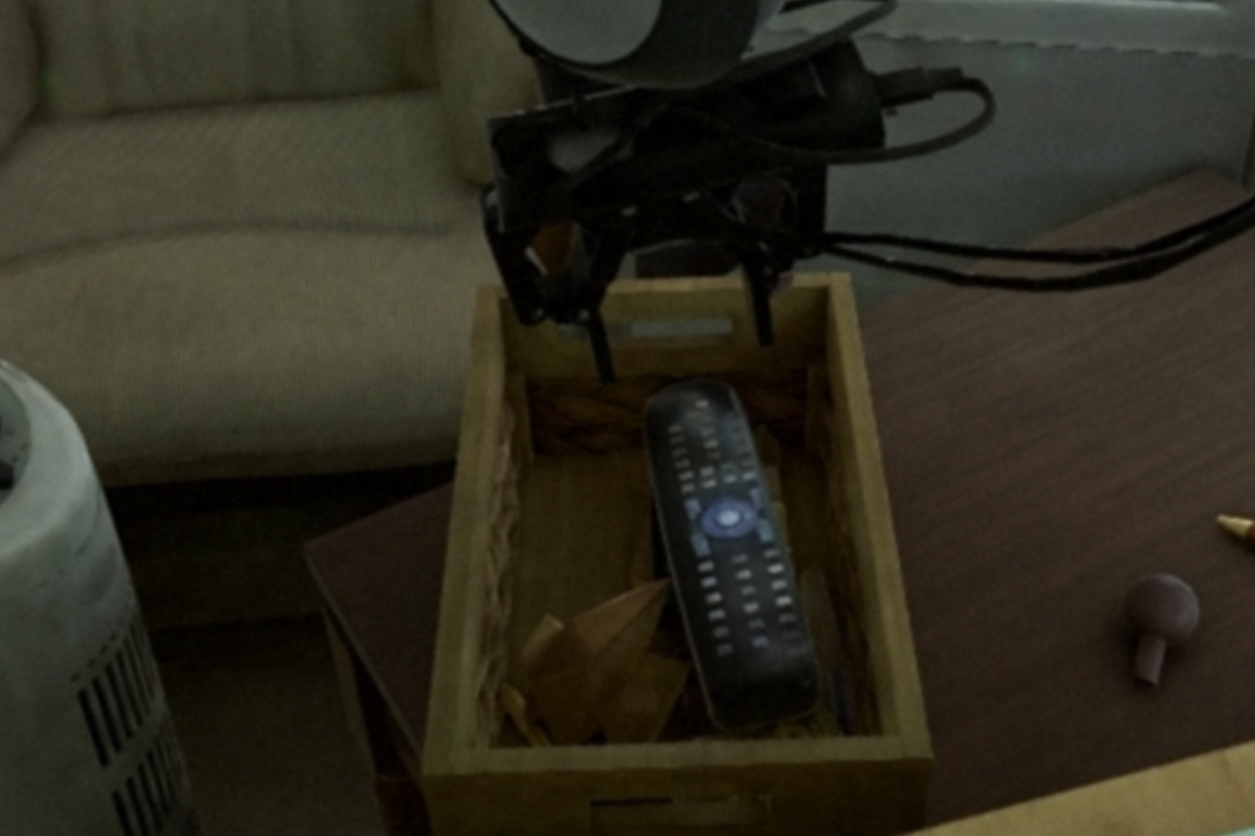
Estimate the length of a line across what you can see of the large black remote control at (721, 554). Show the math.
Actual size ≈ 5.4 cm
Opposite edges: (670, 568), (783, 538)
Apparent size = √((783 − 670)² + (568 − 538)²) = 117 px
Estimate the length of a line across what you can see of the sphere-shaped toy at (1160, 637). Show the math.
Actual size ≈ 4.5 cm
Opposite edges: (1160, 576), (1160, 671)
Apparent size = 671 − 576 = 95 px
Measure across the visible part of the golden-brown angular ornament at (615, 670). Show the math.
Actual size ≈ 6.7 cm
Opposite edges: (523, 693), (667, 658)
Apparent size = √((667 − 523)² + (693 − 658)²) = 148 px
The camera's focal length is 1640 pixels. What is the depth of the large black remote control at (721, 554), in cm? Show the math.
Distance from the camera = focal length × actual size / apparent size = 1640 × 5.4 / 117 = 75.7 cm
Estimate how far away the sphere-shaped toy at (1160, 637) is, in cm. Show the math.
Distance from the camera = focal length × actual size / apparent size = 1640 × 4.5 / 95 = 77.7 cm
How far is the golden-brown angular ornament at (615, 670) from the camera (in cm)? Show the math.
Distance from the camera = focal length × actual size / apparent size = 1640 × 6.7 / 148 = 74.2 cm
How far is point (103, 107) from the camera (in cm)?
152.8
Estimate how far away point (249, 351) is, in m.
1.17
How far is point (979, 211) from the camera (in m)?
1.19
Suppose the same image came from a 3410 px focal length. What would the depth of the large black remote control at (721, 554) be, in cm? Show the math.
Distance from the camera = focal length × actual size / apparent size = 3410 × 5.4 / 117 = 157.4 cm
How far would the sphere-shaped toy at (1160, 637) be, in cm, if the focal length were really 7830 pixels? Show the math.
Distance from the camera = focal length × actual size / apparent size = 7830 × 4.5 / 95 = 370.9 cm
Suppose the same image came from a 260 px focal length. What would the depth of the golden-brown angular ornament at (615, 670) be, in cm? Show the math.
Distance from the camera = focal length × actual size / apparent size = 260 × 6.7 / 148 = 11.8 cm
